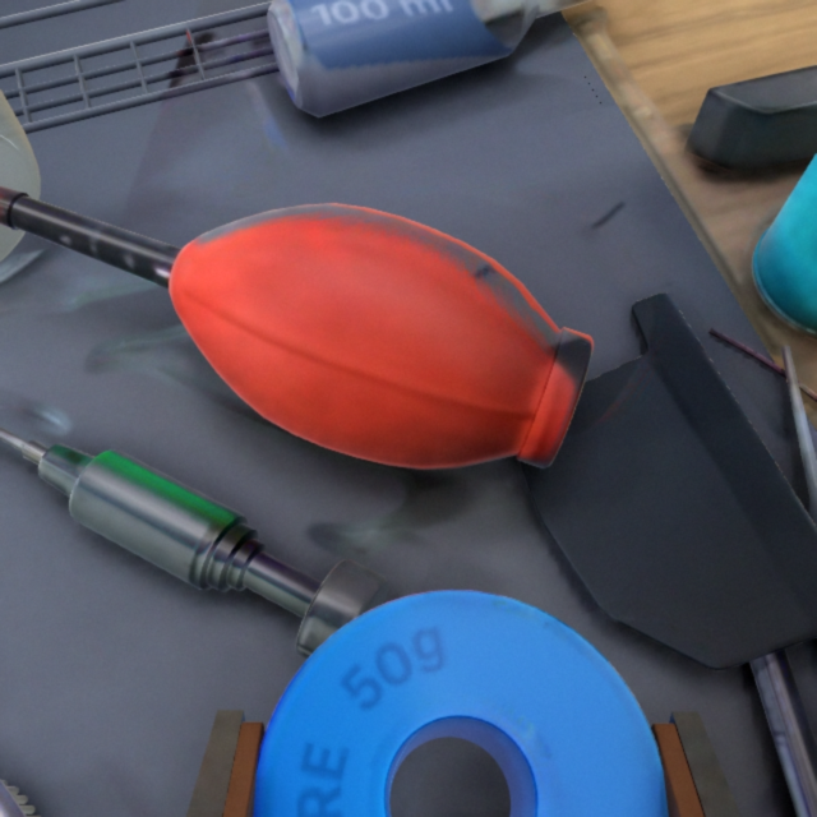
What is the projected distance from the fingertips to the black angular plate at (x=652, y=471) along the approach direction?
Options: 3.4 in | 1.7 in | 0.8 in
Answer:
3.4 in
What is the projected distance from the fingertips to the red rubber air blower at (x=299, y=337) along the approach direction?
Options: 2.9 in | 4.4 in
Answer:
2.9 in
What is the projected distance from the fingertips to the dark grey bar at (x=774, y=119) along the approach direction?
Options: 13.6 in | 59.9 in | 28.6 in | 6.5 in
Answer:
6.5 in
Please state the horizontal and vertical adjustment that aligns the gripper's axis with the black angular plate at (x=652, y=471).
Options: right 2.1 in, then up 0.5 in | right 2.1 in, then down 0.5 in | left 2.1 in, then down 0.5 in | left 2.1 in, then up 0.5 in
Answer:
right 2.1 in, then down 0.5 in
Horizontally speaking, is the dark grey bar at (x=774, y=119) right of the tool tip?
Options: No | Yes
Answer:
Yes
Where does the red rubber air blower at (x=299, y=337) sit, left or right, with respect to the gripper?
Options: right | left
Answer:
left
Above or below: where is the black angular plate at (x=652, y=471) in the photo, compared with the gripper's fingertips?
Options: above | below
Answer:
above
